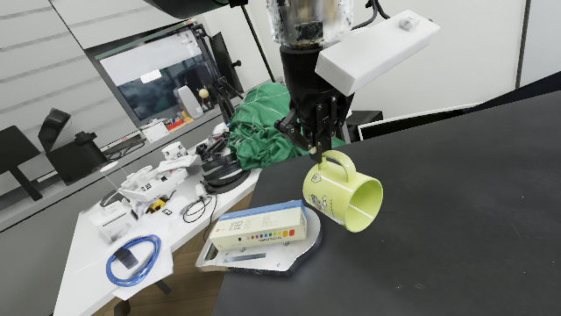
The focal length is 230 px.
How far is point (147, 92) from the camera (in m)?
1.845
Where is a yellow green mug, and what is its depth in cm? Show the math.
Position in the image: (335, 193)
Opposite edges: (311, 168), (377, 213)
Size in pixels = sqrt((377 - 311)^2 + (213 - 168)^2) = 80 px
Physical size ≈ 12.5 cm
Distance = focal length * physical size / size in pixels = 230 * 12.5 / 80 = 35.9 cm
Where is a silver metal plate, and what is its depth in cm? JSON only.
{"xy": [259, 258], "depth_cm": 45.4}
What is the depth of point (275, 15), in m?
0.216
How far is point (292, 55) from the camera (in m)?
0.239
